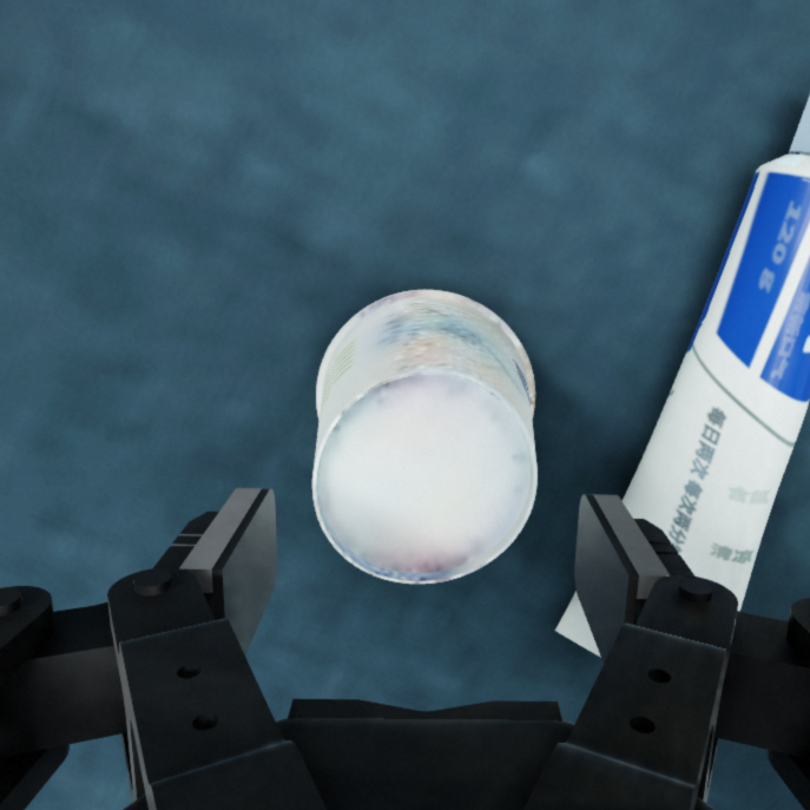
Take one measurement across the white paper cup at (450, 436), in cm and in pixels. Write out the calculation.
Physical size ≈ 5.0 cm
Edge pixels: (317, 436), (534, 436)
Apparent size = 534 − 317 = 217 px
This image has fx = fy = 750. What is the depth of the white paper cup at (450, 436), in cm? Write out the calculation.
Depth = focal length × physical size ÷ apparent size = 750 × 5.0 ÷ 217 = 17.3 cm
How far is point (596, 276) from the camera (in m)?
0.25
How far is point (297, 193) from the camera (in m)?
0.24
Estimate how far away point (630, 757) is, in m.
0.07
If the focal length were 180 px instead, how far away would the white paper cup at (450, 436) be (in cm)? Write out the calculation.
Depth = focal length × physical size ÷ apparent size = 180 × 5.0 ÷ 217 = 4.1 cm
